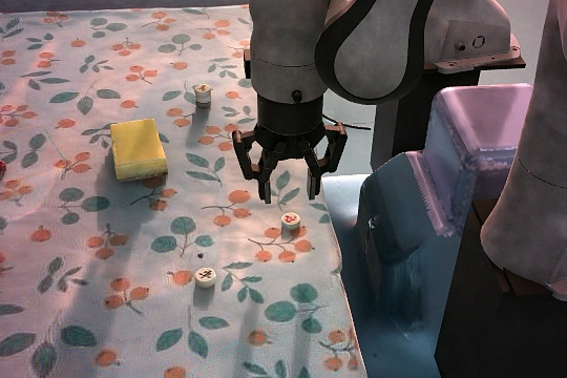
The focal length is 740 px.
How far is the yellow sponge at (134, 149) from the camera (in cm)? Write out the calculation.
Physical size ≈ 6.6 cm
Endpoints: (113, 153), (161, 146)
Size in the image = √((161 - 113)² + (153 - 146)²) = 49 px
Distance from the camera = focal length · physical size / size in the image = 740 · 6.6 / 49 = 99.7 cm
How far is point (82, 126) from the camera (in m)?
1.10
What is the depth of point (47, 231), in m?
0.94
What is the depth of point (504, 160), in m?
1.06
